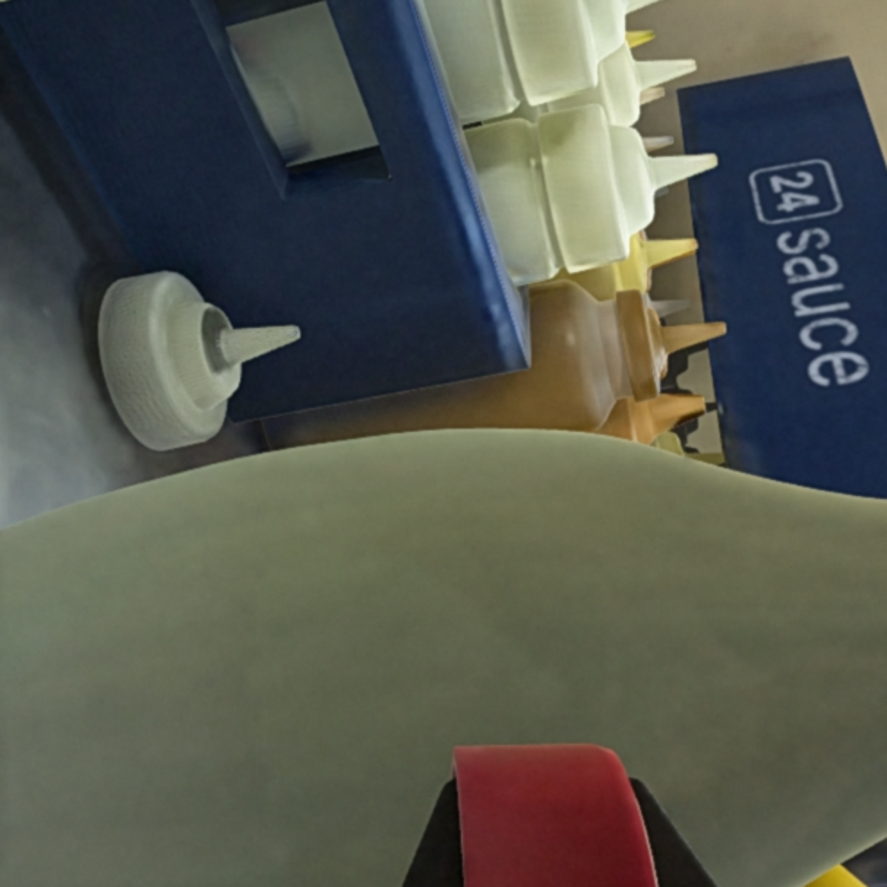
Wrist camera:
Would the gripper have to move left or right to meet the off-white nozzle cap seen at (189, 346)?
Left
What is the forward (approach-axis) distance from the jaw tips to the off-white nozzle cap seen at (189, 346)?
23.5cm
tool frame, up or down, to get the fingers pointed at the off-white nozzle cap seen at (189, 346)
Down
